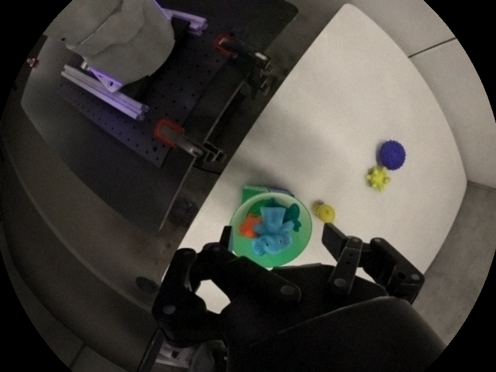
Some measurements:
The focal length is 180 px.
The blue toy near (268,247): still ahead of the fingertips after they advance 20 cm in the direction they face? Answer: No.
If the gripper moves 43 cm in the direction it points, is it still short of the purple ball, or not? Answer: No.
The purple ball — how much sideways and how much up or down to line up (cm)? Leave out the unit. Count left and up as positive. Answer: (-35.8, 8.9)
State the up/down offset of the yellow spiky toy near (377,176) from the gripper's pointing line in the end effector's frame. Report lengths in cm. Leave out the unit. Count up as positive. Answer: 2.2
Project the fingertip-to-yellow rubber toy animal vector onto the approach axis: how long is it (cm)? Leave out the unit. Answer: 18.8
